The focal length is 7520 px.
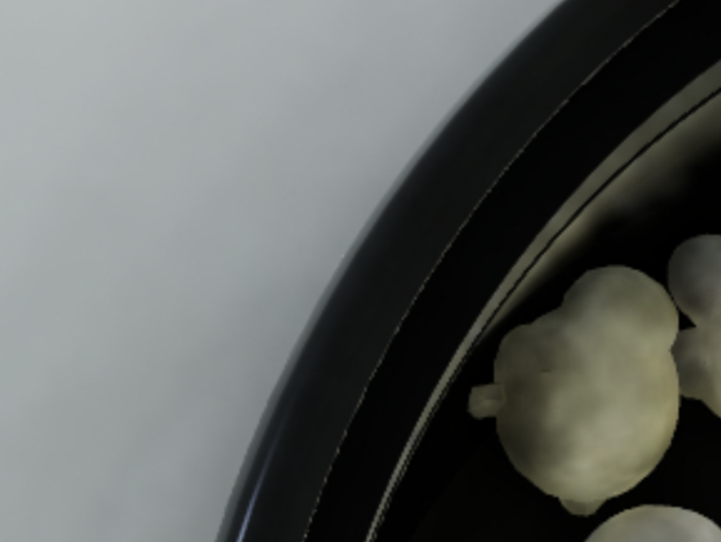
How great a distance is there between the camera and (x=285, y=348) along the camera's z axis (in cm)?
58.2

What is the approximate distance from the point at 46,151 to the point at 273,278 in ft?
0.069

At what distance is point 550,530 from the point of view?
23.06 inches

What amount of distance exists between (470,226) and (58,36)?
2.16 inches

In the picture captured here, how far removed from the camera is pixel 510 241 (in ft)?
1.754

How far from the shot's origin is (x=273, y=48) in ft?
1.915

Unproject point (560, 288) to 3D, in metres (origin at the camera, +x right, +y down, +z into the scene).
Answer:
(0.016, 0.001, 0.588)

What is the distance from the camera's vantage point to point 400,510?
1.909 feet

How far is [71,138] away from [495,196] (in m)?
0.052

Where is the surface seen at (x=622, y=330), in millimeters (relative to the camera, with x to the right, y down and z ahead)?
(20, 5, 575)

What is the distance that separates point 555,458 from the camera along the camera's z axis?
1.889ft

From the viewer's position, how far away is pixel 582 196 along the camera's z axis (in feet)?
1.778

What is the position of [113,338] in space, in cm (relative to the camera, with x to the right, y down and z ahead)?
(-1.9, 0.5, 57.6)

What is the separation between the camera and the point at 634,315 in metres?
0.575

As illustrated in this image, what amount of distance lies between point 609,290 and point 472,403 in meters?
0.014

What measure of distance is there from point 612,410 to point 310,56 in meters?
0.037

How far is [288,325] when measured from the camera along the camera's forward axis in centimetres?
58.2
